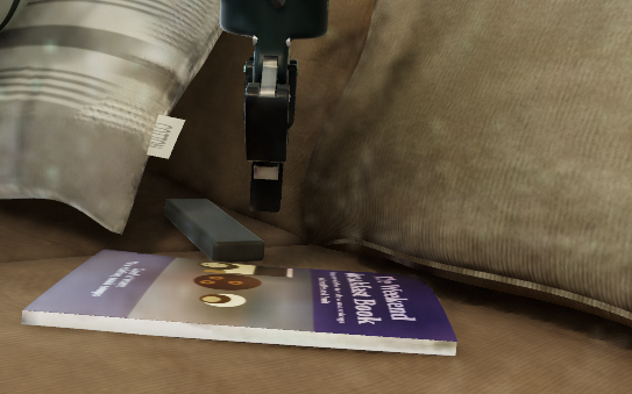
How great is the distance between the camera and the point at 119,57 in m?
0.62

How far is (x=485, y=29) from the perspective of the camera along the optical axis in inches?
18.91

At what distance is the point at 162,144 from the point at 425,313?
0.893ft

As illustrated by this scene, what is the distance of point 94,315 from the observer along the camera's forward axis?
1.285 feet

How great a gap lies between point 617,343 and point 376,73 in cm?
27.9

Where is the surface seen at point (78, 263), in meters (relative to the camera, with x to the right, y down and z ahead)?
(-0.166, 0.045, 0.532)

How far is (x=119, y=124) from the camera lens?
1.919 feet

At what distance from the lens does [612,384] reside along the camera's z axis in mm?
371

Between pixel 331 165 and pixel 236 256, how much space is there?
0.351 feet

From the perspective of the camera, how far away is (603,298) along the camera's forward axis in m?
0.39

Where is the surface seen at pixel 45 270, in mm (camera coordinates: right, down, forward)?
(-179, 48, 507)

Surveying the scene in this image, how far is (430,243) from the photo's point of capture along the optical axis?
1.542 feet

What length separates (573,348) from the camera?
40.9cm

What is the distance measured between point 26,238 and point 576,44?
43.5 cm

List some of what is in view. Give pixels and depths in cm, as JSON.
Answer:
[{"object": "dark grey block", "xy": [190, 217], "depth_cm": 63.0}, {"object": "purple book", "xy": [257, 303], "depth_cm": 42.9}]
